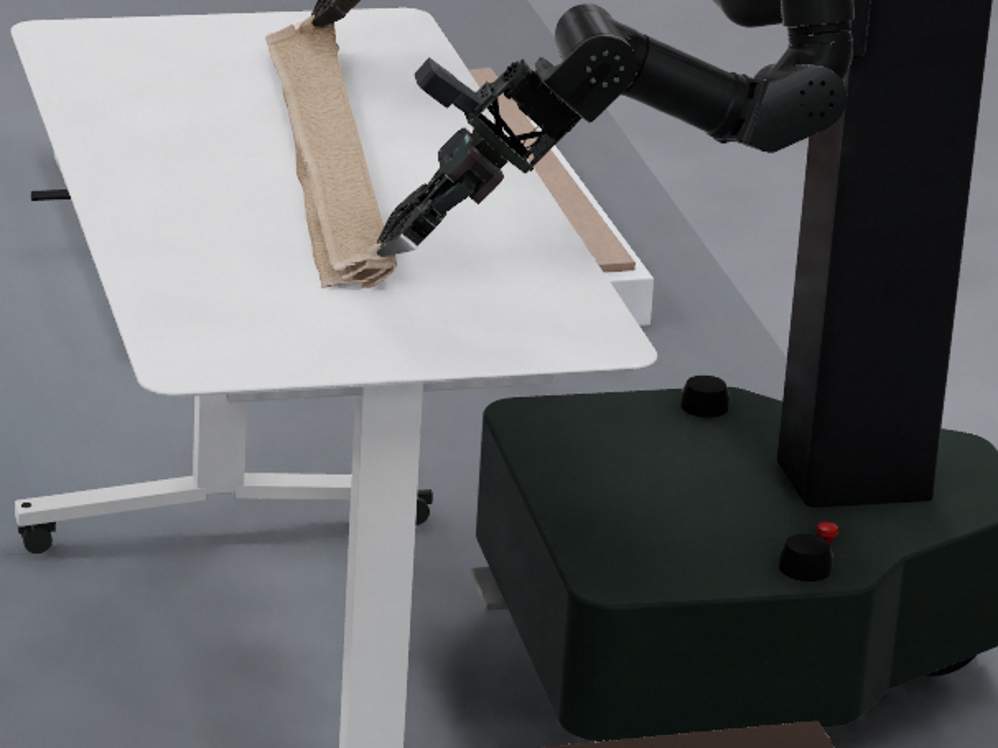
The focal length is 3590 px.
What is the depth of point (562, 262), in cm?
433.4
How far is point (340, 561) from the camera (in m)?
5.26
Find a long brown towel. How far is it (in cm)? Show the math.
Location: (336, 172)
Opposite edges: (296, 163), (362, 146)
Apparent size = √((362 - 296)² + (163 - 146)²) = 68 px
Actual size ≈ 8.6 cm
Distance = focal length · actual size / apparent size = 3590 · 8.6 / 68 = 454.0 cm
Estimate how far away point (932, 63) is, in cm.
452.7
